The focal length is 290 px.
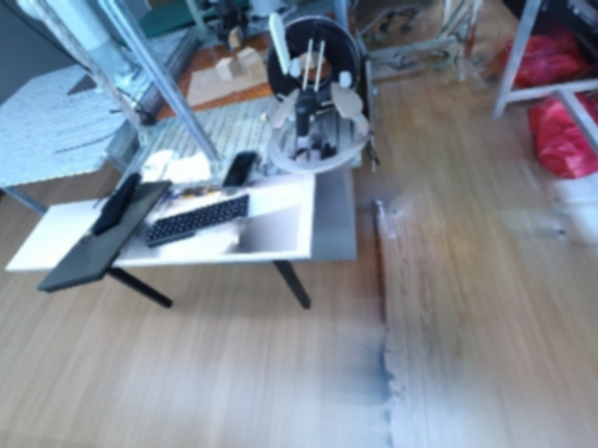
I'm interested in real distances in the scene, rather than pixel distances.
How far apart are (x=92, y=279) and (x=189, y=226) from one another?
28.5 cm

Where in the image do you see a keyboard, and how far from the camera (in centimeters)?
(159, 234), 74.8 centimeters

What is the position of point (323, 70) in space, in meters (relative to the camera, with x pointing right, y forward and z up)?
(0.086, 1.042, 0.555)

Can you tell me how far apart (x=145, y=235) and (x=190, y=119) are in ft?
1.131

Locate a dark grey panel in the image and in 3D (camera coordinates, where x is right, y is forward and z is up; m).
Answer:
(87, 262), at (-0.561, 0.743, -0.101)

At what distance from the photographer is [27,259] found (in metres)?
0.862

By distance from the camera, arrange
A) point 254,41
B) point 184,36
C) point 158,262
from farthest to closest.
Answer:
point 184,36, point 254,41, point 158,262

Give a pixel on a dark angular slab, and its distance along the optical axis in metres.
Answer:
[116,207], 0.819 metres

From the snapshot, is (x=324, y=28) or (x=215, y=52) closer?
(x=324, y=28)

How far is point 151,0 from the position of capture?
234.6 centimetres

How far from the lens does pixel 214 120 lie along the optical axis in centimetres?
103.6

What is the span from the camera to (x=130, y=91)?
1.222 m

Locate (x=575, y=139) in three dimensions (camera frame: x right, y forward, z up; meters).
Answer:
(1.340, 1.447, 0.413)

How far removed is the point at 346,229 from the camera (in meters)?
1.098

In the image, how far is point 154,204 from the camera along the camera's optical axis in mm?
828

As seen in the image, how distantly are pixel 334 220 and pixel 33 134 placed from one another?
1.363 meters

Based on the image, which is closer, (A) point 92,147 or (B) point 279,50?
(B) point 279,50

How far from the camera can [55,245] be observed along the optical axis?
86.8 centimetres

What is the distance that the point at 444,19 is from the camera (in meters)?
2.233

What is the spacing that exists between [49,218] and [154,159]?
0.429 metres

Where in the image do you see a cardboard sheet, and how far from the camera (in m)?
(207, 91), 1.170 m
